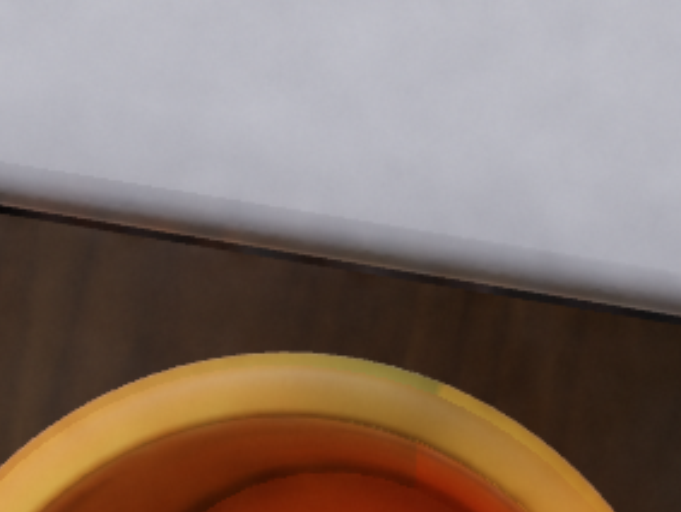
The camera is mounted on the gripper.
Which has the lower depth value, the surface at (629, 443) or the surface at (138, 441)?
The surface at (138, 441)

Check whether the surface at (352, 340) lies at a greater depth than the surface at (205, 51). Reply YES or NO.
YES

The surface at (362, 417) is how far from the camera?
About 104 mm

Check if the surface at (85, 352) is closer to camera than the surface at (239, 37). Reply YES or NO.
NO

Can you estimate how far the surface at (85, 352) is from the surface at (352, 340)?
About 43 mm

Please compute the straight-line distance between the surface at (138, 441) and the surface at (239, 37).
About 30 mm

